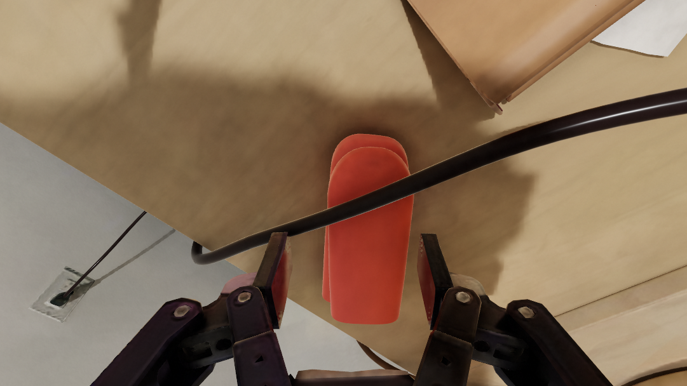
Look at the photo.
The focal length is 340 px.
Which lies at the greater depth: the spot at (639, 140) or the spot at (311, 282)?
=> Of the spot at (639, 140) and the spot at (311, 282), the one with the larger depth is the spot at (311, 282).
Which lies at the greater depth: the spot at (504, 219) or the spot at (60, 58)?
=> Of the spot at (504, 219) and the spot at (60, 58), the one with the larger depth is the spot at (504, 219).
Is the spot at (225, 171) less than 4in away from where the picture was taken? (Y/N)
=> N
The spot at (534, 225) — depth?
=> Along the camera's viewing axis, the spot at (534, 225) is 7.8in out.
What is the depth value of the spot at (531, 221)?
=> From the lens, the spot at (531, 221) is about 7.8in away.
